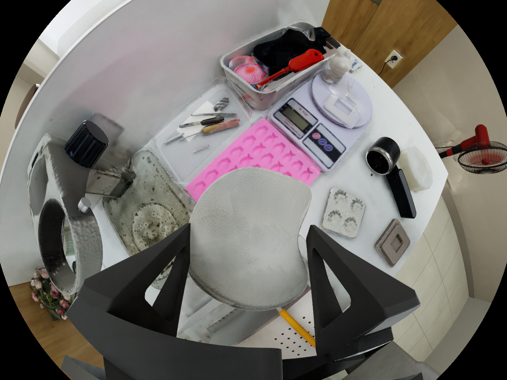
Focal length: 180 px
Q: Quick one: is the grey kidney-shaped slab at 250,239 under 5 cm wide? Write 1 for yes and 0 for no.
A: 0
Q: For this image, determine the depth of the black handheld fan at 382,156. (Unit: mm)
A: 259 mm
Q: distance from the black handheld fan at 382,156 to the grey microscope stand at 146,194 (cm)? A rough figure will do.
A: 42 cm
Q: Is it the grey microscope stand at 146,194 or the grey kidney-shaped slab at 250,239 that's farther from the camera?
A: The grey microscope stand
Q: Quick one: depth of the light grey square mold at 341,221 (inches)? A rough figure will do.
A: 11 in
